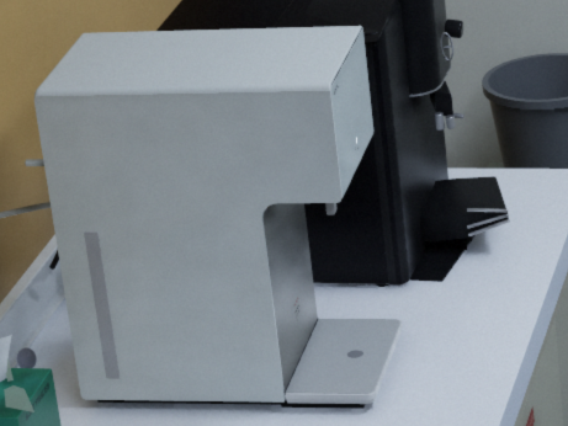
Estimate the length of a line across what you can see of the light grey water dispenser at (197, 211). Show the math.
True size ~ 41.6 cm
Edges: (194, 403), (201, 29)
Size in the image = sqrt((201 - 194)**2 + (403 - 29)**2) = 374 px
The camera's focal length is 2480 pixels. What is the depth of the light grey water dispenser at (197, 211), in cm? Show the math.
Depth = focal length * true size / size in the image = 2480 * 41.6 / 374 = 275.9 cm
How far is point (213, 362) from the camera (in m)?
2.734
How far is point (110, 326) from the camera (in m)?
2.746
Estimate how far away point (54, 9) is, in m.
3.105
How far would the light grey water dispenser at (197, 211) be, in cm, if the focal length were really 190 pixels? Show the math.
Depth = focal length * true size / size in the image = 190 * 41.6 / 374 = 21.1 cm
